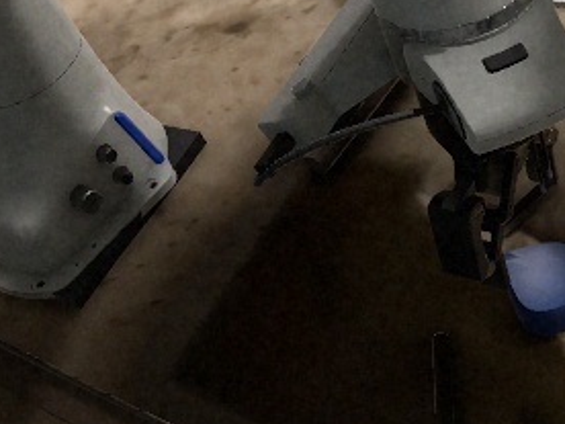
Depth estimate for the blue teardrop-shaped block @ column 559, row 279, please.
The estimated depth of the blue teardrop-shaped block @ column 559, row 279 from the camera is 0.589 meters.
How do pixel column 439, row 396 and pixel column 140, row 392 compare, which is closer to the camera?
In the depth comparison of pixel column 439, row 396 and pixel column 140, row 392, the closer one is pixel column 439, row 396.
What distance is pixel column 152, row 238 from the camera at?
Pixel column 152, row 238 sits 0.809 meters from the camera.
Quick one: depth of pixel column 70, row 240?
In this image, the depth of pixel column 70, row 240 is roughly 0.803 meters.
